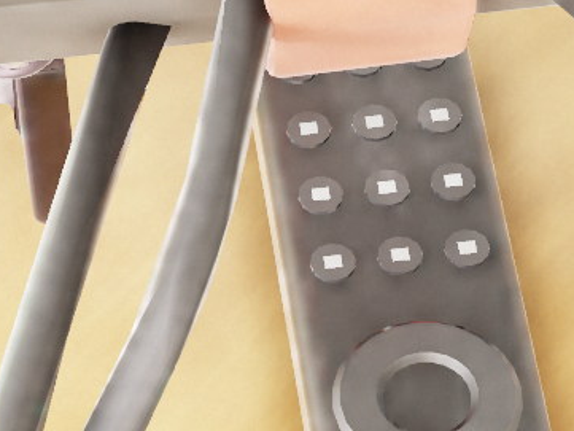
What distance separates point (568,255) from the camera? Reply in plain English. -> Looks like 20.3 inches.
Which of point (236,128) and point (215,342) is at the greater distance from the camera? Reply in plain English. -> Point (215,342).
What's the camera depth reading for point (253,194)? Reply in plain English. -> About 20.5 inches.
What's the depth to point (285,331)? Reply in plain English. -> 20.0 inches or so.
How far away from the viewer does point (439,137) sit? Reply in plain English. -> Approximately 20.0 inches.
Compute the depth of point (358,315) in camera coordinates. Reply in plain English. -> Point (358,315) sits about 19.3 inches away.
